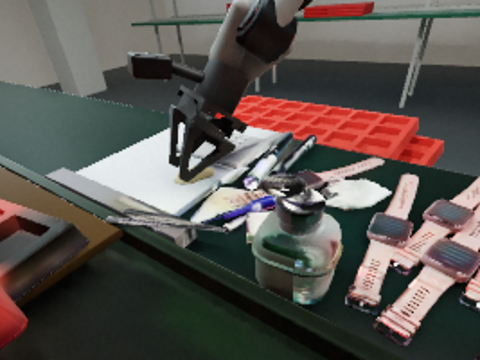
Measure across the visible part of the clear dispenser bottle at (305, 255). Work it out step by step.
Physical size: about 6.7 cm
Opposite edges: (255, 238), (336, 267)
Size in the image = sqrt((336 - 255)^2 + (267 - 238)^2) = 86 px
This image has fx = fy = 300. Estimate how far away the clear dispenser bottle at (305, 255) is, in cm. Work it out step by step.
Distance = focal length * physical size / size in the image = 300 * 6.7 / 86 = 23.4 cm
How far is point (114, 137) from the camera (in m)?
0.603
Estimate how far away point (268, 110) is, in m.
0.834
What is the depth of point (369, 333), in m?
0.228
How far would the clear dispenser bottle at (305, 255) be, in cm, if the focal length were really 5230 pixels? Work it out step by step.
Distance = focal length * physical size / size in the image = 5230 * 6.7 / 86 = 407.5 cm
